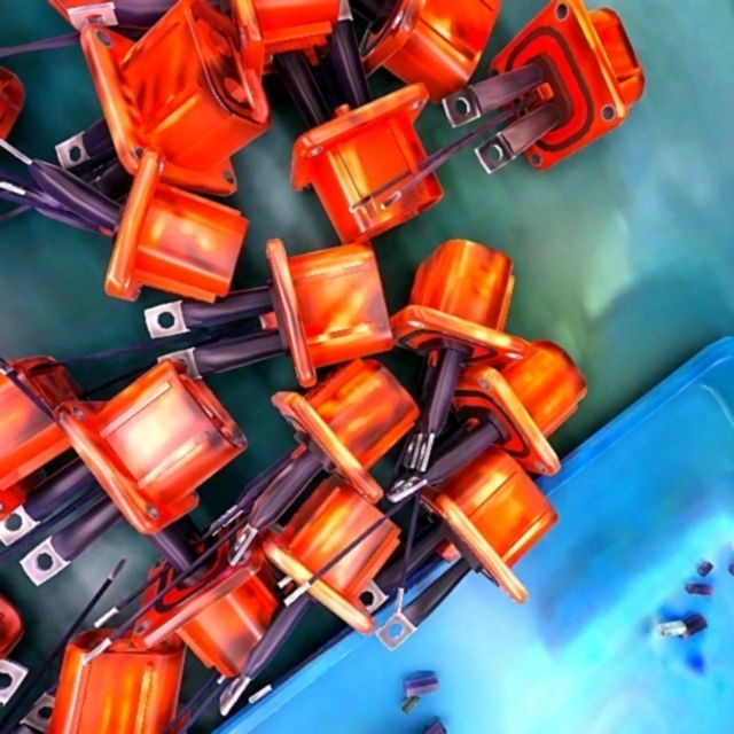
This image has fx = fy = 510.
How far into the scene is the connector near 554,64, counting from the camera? I'd say 153 mm.
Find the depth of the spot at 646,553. It's roughly 195 mm from the lens.
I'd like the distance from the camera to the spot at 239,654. Roughly 139 mm.
